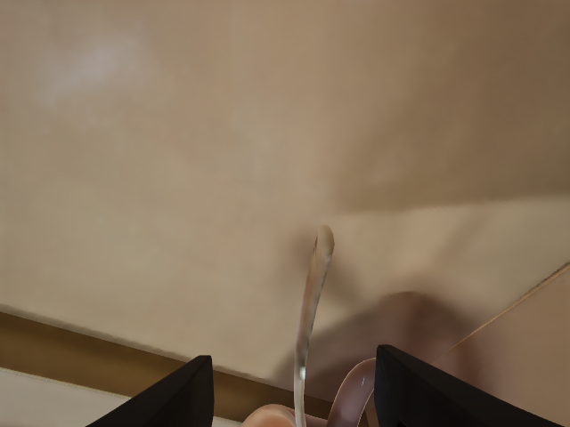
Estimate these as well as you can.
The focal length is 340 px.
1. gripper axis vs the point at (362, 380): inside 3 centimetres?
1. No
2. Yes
1.
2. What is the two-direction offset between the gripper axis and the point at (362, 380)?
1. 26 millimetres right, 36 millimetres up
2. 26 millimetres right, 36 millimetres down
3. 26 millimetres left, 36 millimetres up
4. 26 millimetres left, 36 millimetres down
2.
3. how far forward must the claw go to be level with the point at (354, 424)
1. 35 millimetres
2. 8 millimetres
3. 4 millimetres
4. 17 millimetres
1.
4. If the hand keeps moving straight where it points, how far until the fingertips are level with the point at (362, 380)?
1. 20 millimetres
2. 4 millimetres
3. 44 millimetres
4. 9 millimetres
3.
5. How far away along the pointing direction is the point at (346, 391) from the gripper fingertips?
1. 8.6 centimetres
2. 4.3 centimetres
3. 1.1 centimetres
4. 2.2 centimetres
2.
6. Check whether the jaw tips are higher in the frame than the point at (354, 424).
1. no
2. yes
2.
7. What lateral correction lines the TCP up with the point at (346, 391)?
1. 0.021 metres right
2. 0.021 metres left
1.
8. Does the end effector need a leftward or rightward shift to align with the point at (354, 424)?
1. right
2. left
1.
